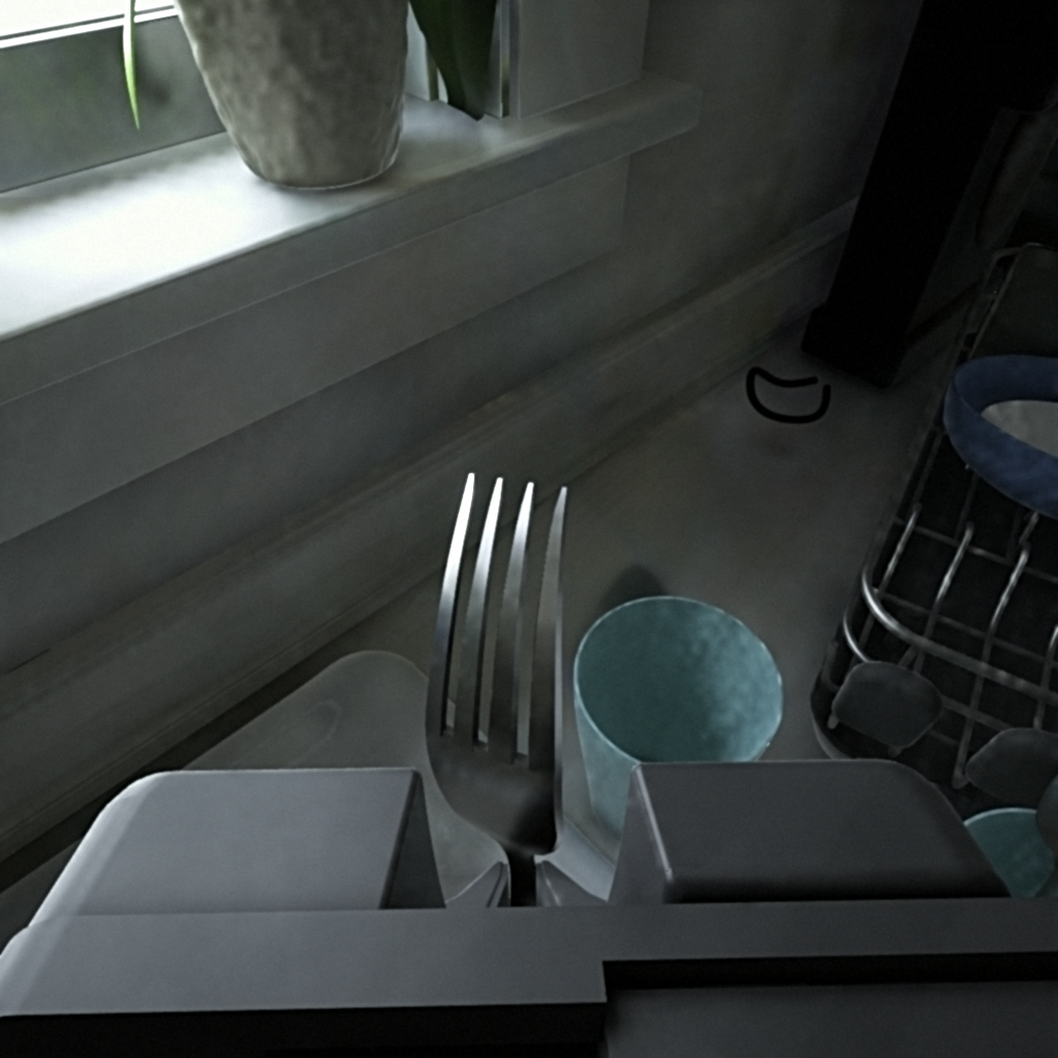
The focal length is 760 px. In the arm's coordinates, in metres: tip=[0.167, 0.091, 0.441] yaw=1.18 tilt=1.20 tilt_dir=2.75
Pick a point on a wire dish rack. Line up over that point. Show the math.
Wire dish rack: pixel (1017, 759)
Where the gripper would land: below the picture
Error right in the picture ≈ 0.199 m
Error up in the picture ≈ 0.083 m
Picture right, in the arm's axes = (cos(yaw), sin(yaw)) = (cos(1.18), sin(1.18)) = (0.381, 0.925)
Picture up, in the arm's axes = (-sin(yaw), cos(yaw)) = (-0.925, 0.381)
Move = error right * picture right + error up * picture up = 0.199 * (0.381, 0.925) + 0.083 * (-0.925, 0.381) = (-0.001, 0.216) m
New position = tip + move = (0.167, 0.091) + (-0.001, 0.216) = (0.166, 0.307) m
Length of the move = sqrt((-0.001)^2 + 0.216^2) = 0.216 m
Already lined up (within 0.02 m)? 0.216 >= 0.02, so no
